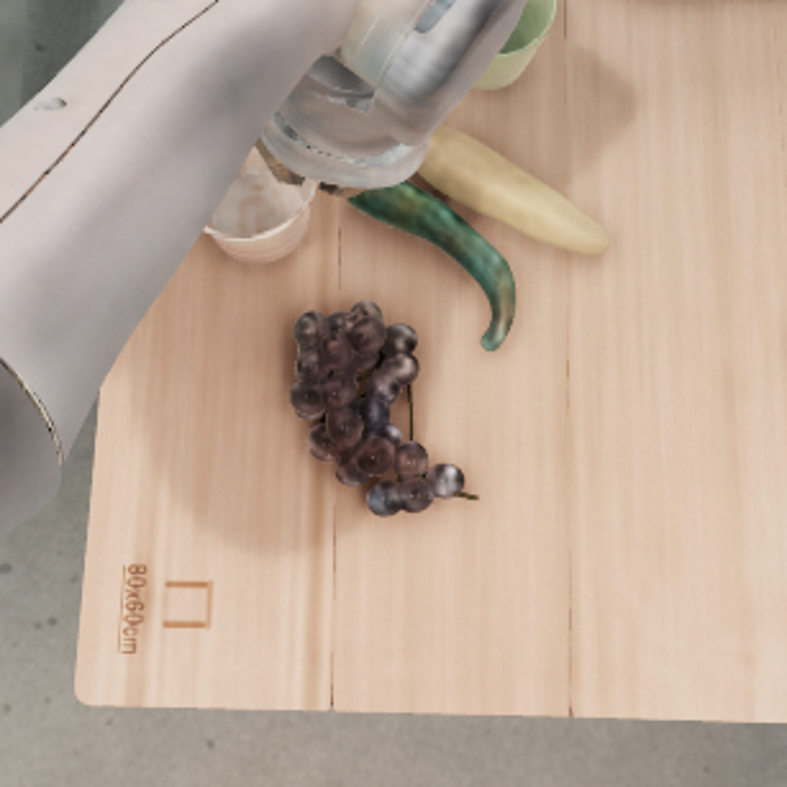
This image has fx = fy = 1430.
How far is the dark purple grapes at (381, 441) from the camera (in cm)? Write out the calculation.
True size ≈ 13.5 cm
Edges: (332, 312), (408, 512)
Apparent size = √((408 − 332)² + (512 − 312)²) = 214 px
Distance = focal length × true size ÷ apparent size = 1430 × 13.5 ÷ 214 = 90.2 cm
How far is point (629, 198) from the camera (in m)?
0.948
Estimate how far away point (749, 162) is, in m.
0.951
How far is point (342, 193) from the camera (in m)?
0.835
